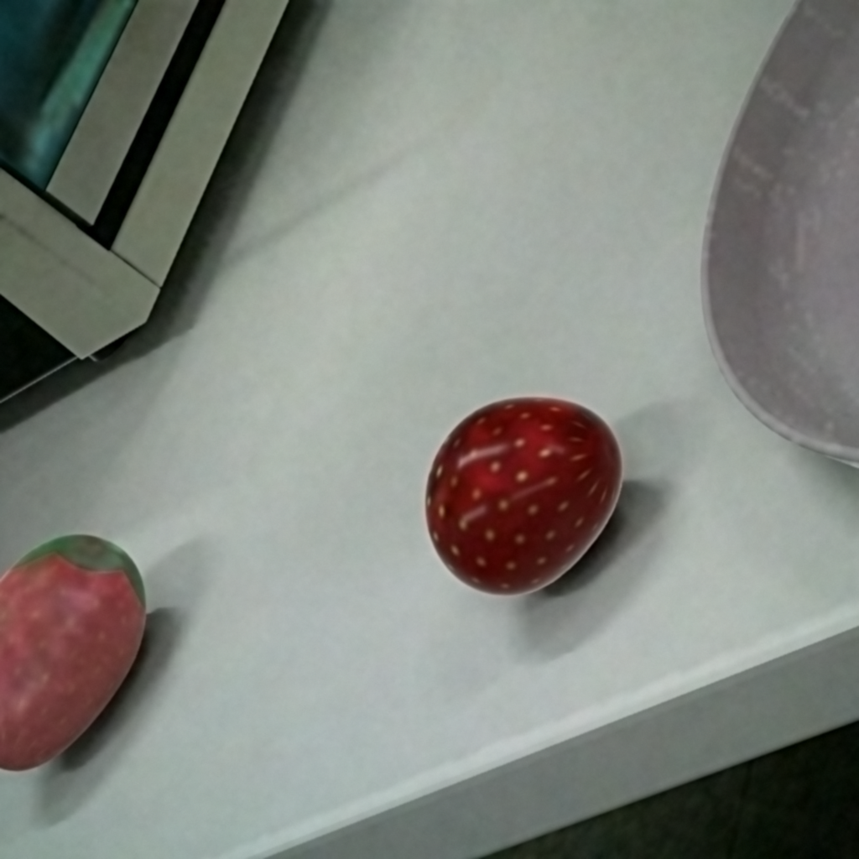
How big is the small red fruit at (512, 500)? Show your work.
Physical span ~ 4.5 cm
Edges: (459, 580), (577, 403)
Span in pixels = sqrt((577 - 459)**2 + (580 - 403)**2) = 213 px
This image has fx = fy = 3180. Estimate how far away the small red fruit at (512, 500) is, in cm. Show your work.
Depth = focal length * physical span / span in pixels = 3180 * 4.5 / 213 = 67.2 cm
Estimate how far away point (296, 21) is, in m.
1.059
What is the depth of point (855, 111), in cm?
71.0
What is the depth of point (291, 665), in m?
0.756
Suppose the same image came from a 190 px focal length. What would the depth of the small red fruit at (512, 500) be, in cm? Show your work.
Depth = focal length * physical span / span in pixels = 190 * 4.5 / 213 = 4.0 cm
